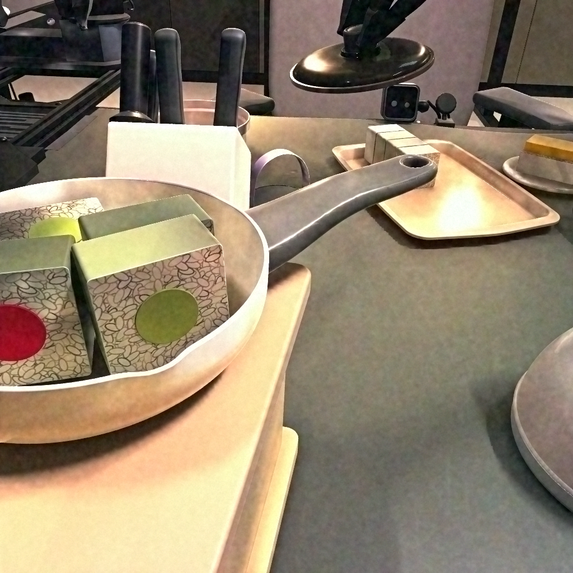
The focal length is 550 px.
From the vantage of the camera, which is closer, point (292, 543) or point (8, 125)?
point (292, 543)

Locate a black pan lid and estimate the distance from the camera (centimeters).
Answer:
(369, 69), 41.9 centimeters

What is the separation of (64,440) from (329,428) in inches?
7.17

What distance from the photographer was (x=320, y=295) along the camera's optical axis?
0.398 metres

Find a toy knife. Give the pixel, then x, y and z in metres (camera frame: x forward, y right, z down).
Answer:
[230,53], at (0.287, -0.030, -0.123)

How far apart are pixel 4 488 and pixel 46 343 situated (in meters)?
0.039

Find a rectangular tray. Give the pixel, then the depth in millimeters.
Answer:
(466,198), 537 millimeters

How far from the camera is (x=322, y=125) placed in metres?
0.720

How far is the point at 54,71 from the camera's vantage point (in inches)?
35.14

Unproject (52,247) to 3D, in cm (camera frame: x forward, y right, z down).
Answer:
(15.3, -6.5, -1.1)

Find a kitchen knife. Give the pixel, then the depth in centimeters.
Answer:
(166, 79), 29.2 centimeters

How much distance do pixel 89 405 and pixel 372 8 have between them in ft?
1.289

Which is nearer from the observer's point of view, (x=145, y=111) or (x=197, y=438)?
(x=197, y=438)

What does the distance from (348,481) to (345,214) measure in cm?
13.8

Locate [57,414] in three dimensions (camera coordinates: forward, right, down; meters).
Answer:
(0.125, -0.052, 0.029)

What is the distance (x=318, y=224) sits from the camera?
19.9cm

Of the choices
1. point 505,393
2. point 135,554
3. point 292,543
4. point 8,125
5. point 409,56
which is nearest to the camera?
point 135,554

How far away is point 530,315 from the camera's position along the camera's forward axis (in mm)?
385

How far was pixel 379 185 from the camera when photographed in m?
0.211

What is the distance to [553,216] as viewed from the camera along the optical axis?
48.6cm

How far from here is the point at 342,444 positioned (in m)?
0.287

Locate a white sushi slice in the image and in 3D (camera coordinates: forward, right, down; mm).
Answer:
(369,155), at (601, 91, -144)
